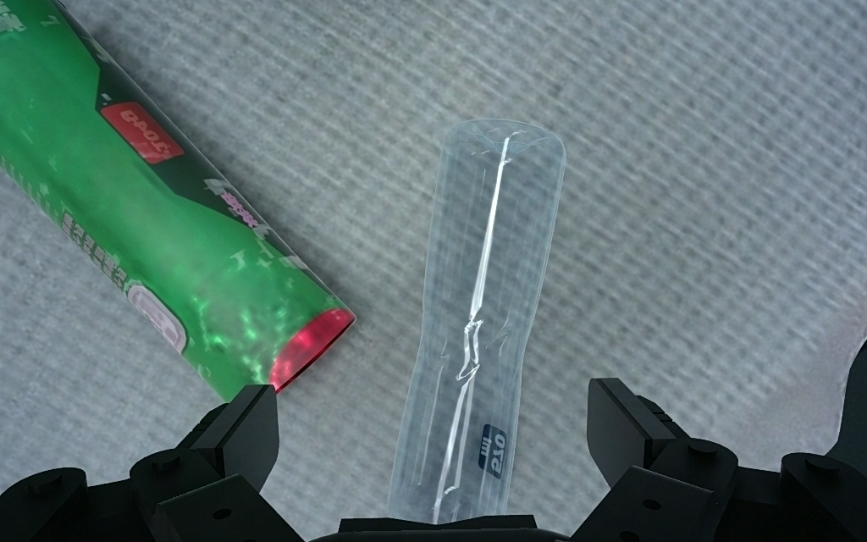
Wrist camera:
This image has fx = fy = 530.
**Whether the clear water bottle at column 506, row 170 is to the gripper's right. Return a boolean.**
True

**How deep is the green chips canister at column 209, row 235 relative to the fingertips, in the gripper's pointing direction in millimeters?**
The gripper's remaining advance to be level with the green chips canister is 73 mm.

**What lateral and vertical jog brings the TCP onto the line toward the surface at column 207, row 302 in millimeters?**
For a straight-on approach to the surface at column 207, row 302, shift the end effector 89 mm to the left and 15 mm up.

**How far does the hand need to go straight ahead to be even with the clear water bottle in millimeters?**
The approach-axis offset between the TCP and the clear water bottle is 84 mm.

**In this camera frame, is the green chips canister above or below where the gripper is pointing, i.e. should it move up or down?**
Aiming the end effector at the green chips canister requires, in the camera image, a move up.

